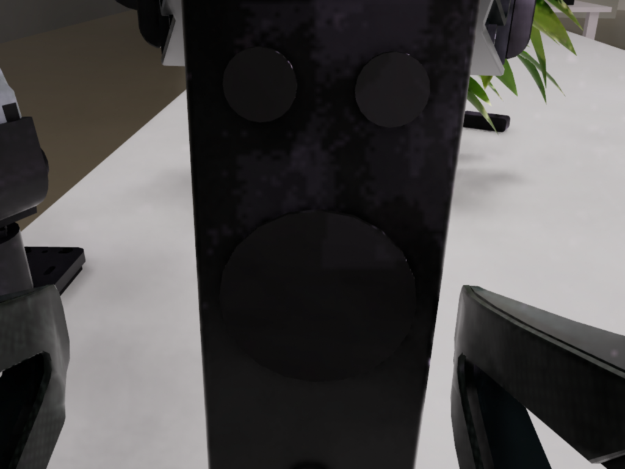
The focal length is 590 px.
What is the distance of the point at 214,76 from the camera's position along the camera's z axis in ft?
0.237

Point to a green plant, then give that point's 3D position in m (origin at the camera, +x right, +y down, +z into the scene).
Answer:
(542, 17), at (0.238, -0.225, 0.616)

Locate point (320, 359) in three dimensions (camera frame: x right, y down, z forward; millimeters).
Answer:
(1, 19, 88)

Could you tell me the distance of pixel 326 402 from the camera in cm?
9.2

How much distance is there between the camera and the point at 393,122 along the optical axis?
73 mm

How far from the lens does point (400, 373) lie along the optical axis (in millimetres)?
90

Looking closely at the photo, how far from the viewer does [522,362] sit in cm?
6.6

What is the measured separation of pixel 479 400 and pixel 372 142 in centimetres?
4.2

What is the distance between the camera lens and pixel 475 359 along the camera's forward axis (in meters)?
0.082

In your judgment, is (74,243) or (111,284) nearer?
(111,284)

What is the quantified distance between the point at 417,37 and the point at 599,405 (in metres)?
0.044

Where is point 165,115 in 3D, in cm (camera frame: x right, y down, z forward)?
(-26.4, -21.4, 106.2)

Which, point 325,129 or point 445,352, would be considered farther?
point 445,352

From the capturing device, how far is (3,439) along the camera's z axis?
0.084 metres

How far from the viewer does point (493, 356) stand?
3.00 inches

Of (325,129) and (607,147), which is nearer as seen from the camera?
(325,129)

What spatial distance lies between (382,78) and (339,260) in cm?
2.5

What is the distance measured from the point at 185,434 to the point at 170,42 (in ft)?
0.935
